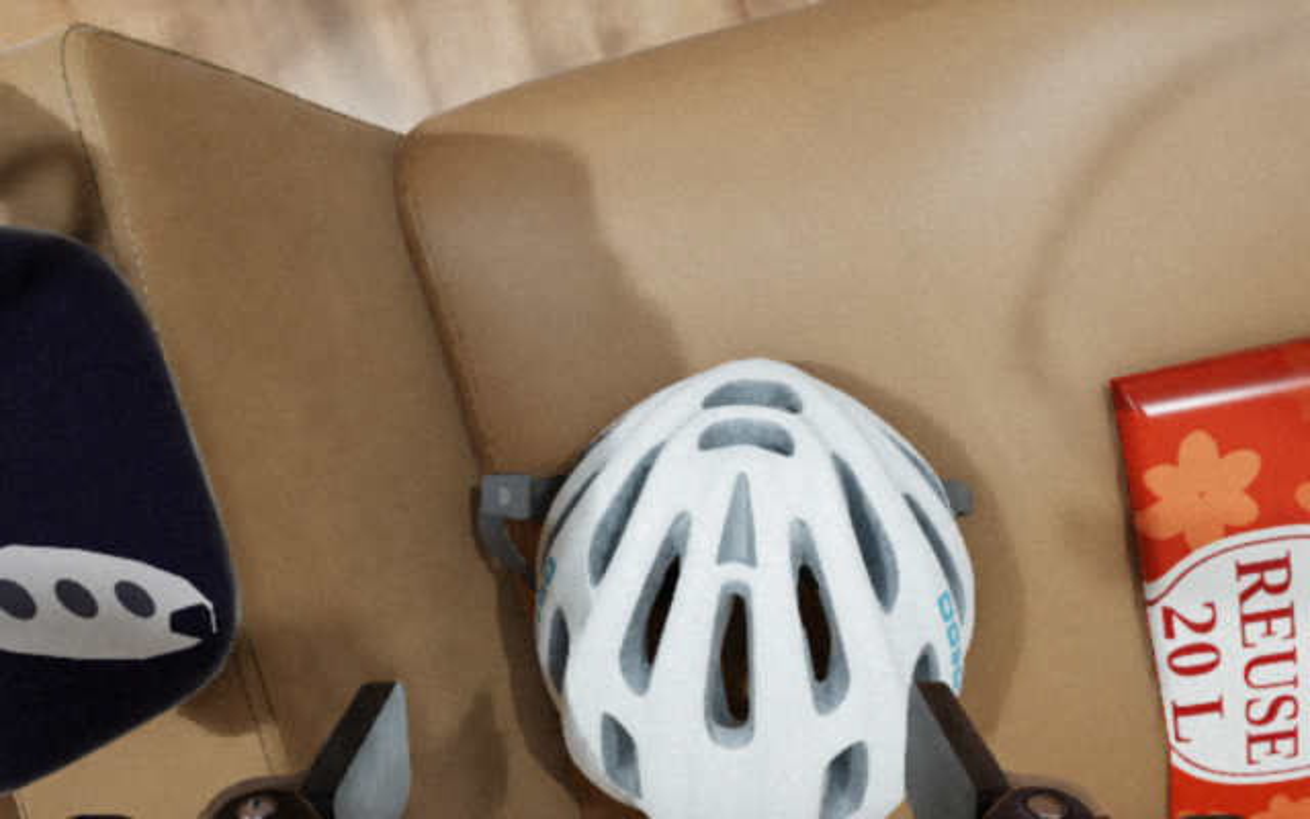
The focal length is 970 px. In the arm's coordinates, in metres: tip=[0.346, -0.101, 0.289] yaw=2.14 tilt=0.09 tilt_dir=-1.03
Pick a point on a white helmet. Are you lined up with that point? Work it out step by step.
White helmet: pixel (830, 494)
Going straight down, the gripper lands at: (700, 456)
Offset right in the picture ≈ 0.054 m
Offset up in the picture ≈ -0.013 m
Picture right, in the arm's axes = (cos(yaw), sin(yaw)) = (cos(2.14), sin(2.14)) = (-0.539, 0.842)
Picture up, in the arm's axes = (-sin(yaw), cos(yaw)) = (-0.842, -0.539)
Move = offset right · picture right + offset up · picture up = 0.054 · (-0.539, 0.842) + (-0.013) · (-0.842, -0.539) = (-0.018, 0.052) m
New position = tip + move = (0.346, -0.101) + (-0.018, 0.052) = (0.328, -0.049) m
Length of the move = √((-0.018)² + 0.052²) = 0.055 m
Lined up (within 0.02 m)? 0.055 ≥ 0.02, so no
